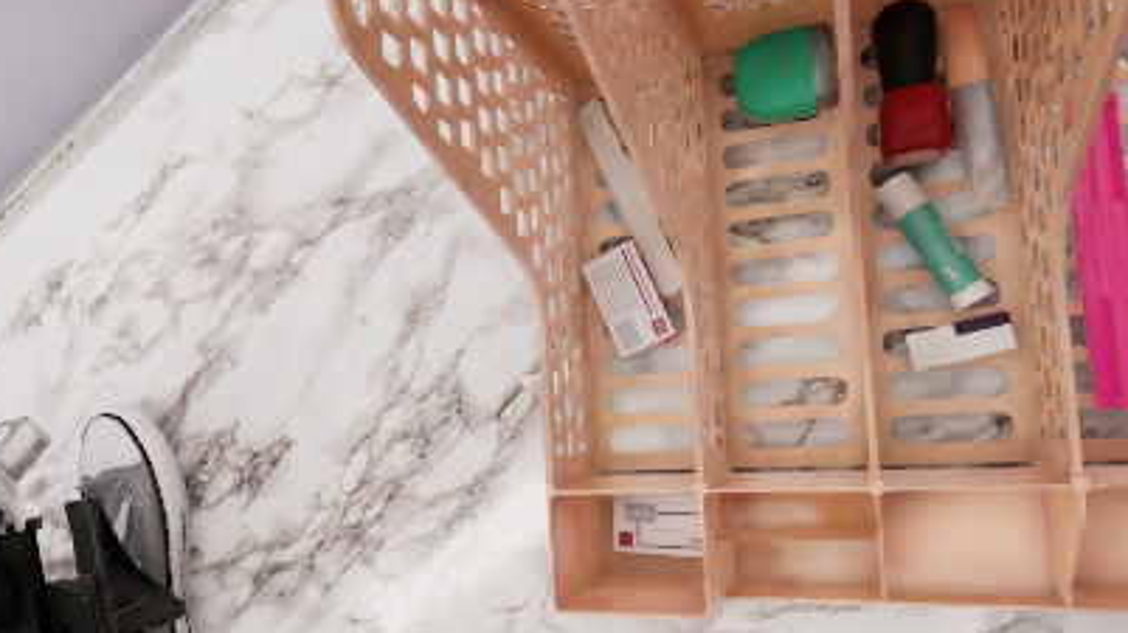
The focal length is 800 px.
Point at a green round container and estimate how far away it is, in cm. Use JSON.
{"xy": [777, 74], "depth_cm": 45.9}
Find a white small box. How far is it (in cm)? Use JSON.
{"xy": [634, 324], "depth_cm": 49.0}
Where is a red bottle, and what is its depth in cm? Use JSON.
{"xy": [912, 63], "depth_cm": 42.6}
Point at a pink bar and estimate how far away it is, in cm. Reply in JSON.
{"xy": [1115, 271], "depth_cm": 40.1}
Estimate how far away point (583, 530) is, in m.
0.475
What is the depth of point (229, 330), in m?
0.627
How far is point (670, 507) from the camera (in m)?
0.478
